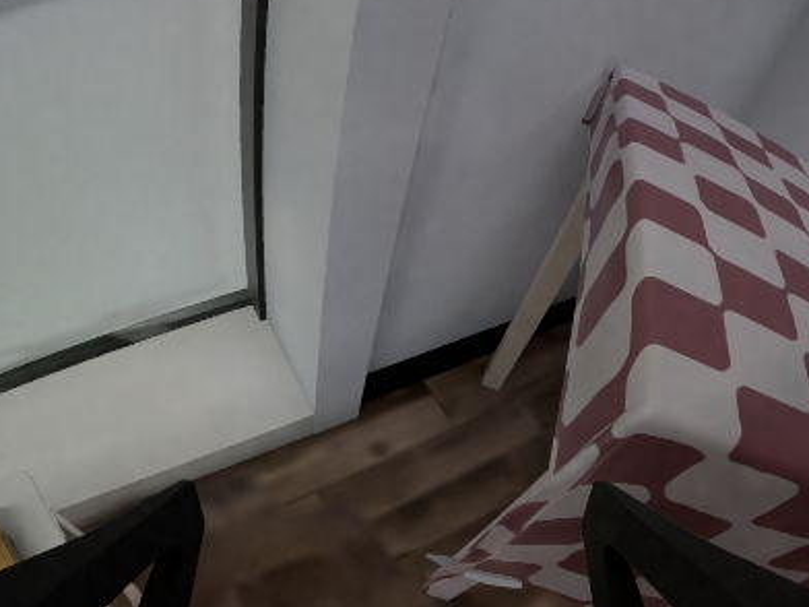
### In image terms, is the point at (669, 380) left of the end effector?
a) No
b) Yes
a

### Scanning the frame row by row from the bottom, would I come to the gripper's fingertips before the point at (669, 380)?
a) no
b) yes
b

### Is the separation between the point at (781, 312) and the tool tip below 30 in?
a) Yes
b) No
a

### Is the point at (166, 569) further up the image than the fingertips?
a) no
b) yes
a

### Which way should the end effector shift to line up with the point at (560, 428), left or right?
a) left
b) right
b

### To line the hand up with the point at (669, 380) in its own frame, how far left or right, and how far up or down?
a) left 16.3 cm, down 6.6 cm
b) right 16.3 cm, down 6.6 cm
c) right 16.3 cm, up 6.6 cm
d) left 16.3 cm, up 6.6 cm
b

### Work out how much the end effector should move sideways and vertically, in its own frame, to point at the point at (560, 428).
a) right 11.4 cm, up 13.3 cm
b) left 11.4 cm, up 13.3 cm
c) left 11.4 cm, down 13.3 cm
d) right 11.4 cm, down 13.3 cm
d

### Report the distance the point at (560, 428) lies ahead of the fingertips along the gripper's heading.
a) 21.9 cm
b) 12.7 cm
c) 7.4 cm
a

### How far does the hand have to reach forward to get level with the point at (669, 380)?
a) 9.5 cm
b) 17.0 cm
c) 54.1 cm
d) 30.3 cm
b

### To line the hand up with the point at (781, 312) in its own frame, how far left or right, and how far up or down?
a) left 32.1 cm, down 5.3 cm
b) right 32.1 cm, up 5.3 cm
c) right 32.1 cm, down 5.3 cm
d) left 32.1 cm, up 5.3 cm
c

